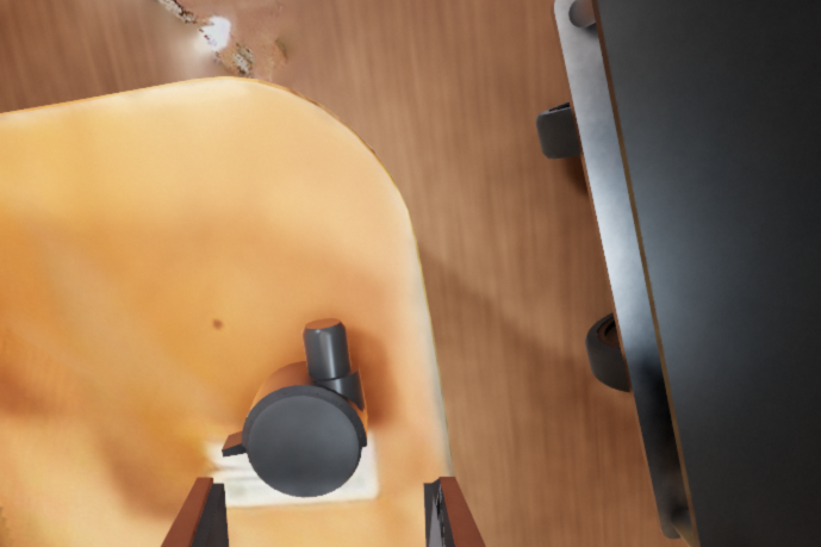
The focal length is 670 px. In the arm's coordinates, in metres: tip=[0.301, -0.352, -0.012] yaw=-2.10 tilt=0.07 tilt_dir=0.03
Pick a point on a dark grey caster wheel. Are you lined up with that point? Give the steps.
Dark grey caster wheel: pixel (324, 404)
Where the gripper would land: (332, 474)
Error right in the image ≈ -0.001 m
Error up in the image ≈ 0.022 m
Image right, in the arm's axes = (cos(yaw), sin(yaw)) = (cos(-2.10), sin(-2.10)) = (-0.505, -0.863)
Image up, in the arm's axes = (-sin(yaw), cos(yaw)) = (0.863, -0.505)
Move = error right · image right + error up · image up = -0.001 · (-0.505, -0.863) + 0.022 · (0.863, -0.505) = (0.019, -0.010) m
Goal = tip + move = (0.301, -0.352) + (0.019, -0.010) = (0.320, -0.362) m
Distance to move = √(0.019² + (-0.010)²) = 0.021 m
Lined up (within 0.02 m)? 0.021 ≥ 0.02, so no
